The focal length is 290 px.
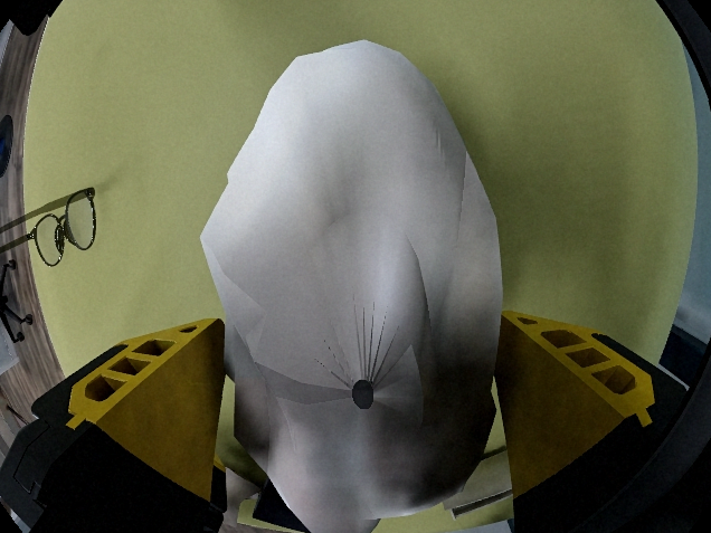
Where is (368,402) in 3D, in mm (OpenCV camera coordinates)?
(3, 35, 70)

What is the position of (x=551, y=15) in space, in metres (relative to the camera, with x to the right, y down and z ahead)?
(0.157, -0.201, 0.134)

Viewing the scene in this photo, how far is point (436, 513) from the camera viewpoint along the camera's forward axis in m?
0.271

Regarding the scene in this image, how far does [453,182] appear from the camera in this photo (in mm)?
70

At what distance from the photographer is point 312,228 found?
0.081 metres

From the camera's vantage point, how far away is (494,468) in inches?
8.32

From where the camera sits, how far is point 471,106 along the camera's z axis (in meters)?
0.161

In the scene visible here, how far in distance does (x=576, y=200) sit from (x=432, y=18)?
0.549 ft

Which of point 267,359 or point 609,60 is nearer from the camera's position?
point 267,359

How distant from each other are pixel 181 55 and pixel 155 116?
5.1 centimetres

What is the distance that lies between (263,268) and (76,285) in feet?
0.931

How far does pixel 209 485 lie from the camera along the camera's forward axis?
7.0 centimetres

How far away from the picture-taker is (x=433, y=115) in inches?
2.77

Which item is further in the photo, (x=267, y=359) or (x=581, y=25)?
(x=581, y=25)

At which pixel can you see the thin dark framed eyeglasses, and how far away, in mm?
(53, 247), 184 mm

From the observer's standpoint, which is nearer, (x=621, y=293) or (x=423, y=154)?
(x=423, y=154)

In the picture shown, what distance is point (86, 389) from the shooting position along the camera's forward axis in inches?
1.75

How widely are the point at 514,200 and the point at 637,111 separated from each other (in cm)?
17.6
